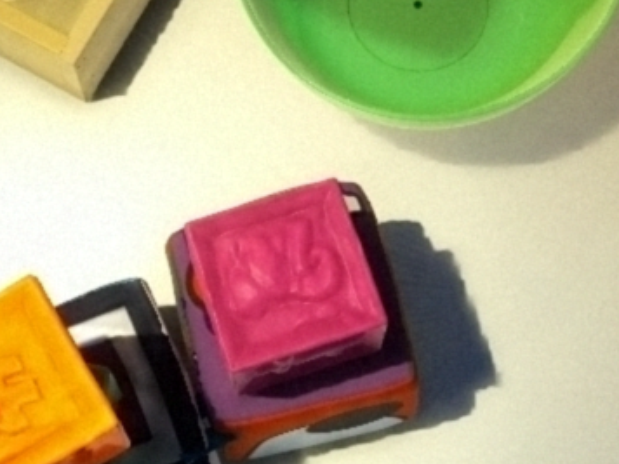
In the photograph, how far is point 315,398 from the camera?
2.146 ft

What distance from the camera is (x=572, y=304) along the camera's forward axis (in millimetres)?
744

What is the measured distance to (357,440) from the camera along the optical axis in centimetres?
73.0

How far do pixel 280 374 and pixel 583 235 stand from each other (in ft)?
0.540

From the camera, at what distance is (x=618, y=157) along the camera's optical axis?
29.86 inches

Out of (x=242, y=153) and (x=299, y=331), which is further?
(x=242, y=153)

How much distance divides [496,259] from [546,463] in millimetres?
84

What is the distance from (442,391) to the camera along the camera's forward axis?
2.411ft

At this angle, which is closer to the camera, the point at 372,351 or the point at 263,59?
the point at 372,351

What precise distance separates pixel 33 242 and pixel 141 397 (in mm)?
120

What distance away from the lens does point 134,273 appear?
0.743 meters

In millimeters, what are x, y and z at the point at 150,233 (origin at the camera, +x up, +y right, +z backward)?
(-1, -64, -746)

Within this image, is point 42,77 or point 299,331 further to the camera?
point 42,77

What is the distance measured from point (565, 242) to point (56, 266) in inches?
8.07

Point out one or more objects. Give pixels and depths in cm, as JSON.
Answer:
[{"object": "orange block", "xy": [23, 423], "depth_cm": 54.5}, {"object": "pink block", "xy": [294, 258], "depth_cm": 61.1}]

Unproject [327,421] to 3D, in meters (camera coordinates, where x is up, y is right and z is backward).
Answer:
(-0.069, 0.007, -0.680)

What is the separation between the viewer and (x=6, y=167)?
2.465 feet

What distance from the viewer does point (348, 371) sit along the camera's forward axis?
65.6 centimetres
